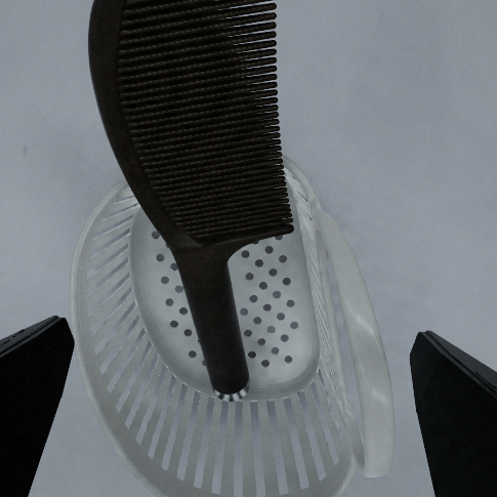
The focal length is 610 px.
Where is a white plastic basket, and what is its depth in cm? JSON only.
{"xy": [303, 288], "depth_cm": 30.3}
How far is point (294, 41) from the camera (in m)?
0.284
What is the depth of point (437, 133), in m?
0.292
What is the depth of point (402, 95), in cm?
28.8
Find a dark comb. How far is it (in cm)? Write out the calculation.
Location: (207, 178)
Edge pixels: (123, 175), (283, 165)
Span in the image = sqrt((283 - 123)^2 + (175 - 165)^2) = 160 px
Physical span: about 5.1 cm
Depth = focal length * physical span / span in the image = 610 * 5.1 / 160 = 19.4 cm
